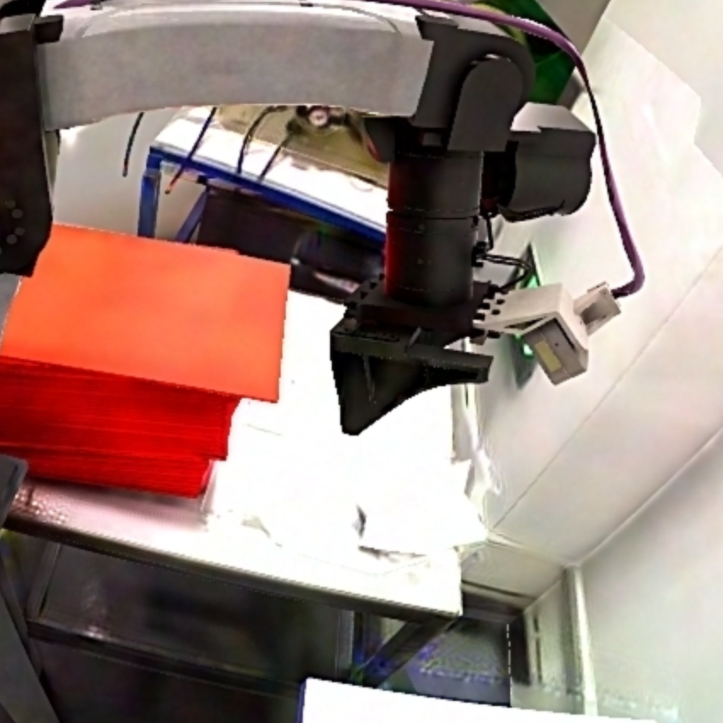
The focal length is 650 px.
(1) Please tell me the depth of the surface at x=475, y=533 as seen from the camera. A rough figure will do.
Solution: 76 cm.
(2) how far the surface at x=546, y=352 from the surface at x=489, y=75
A rough figure will do.
Solution: 17 cm.
(3) quick q: the surface at x=162, y=475 under 100 cm from the cam? Write 1 for yes and 0 for no.
Solution: 1
(4) Which one is closer to the lens, the surface at x=22, y=694 or the surface at x=79, y=121, in this image?
Solution: The surface at x=79, y=121.
(5) Guess how far the surface at x=489, y=75 is from the lens. A rough figure will do.
Solution: 30 cm.
(6) What depth does the camera see the surface at x=436, y=291 at? A rough figure will do.
Solution: 39 cm.
(7) depth from camera for the surface at x=546, y=352
A rough figure will do.
Solution: 38 cm.
